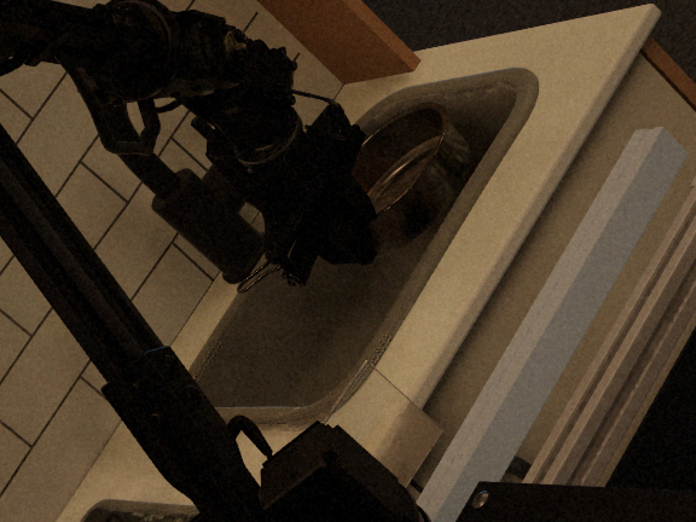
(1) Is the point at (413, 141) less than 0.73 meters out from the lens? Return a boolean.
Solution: false
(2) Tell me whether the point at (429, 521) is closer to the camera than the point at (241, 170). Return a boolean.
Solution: true
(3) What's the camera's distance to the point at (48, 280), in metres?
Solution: 0.93 meters
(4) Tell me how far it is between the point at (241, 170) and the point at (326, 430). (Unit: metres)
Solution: 0.40 meters
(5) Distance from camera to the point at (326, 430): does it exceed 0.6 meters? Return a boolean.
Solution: true
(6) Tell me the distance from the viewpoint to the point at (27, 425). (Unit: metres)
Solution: 1.39 meters
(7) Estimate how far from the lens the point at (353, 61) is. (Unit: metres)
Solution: 1.49 meters
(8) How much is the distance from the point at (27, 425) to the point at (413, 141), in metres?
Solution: 0.27 meters
